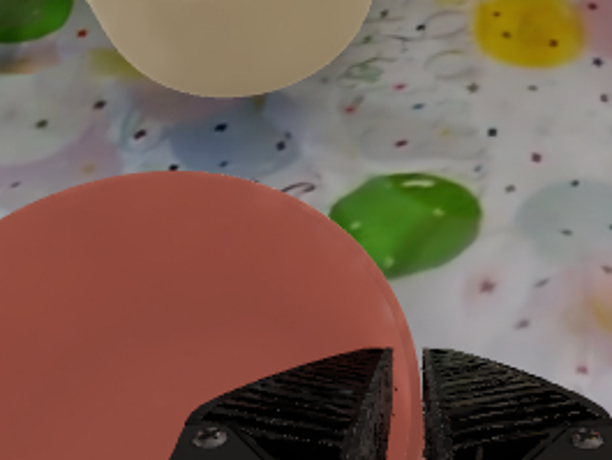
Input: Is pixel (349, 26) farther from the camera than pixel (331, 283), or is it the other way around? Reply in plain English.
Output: Of the pair pixel (349, 26) and pixel (331, 283), the one farther out is pixel (349, 26).
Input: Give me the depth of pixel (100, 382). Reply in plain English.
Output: From the viewpoint of this photo, pixel (100, 382) is 8.9 in away.
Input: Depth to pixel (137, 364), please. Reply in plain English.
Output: Pixel (137, 364) is at a depth of 9.0 in.
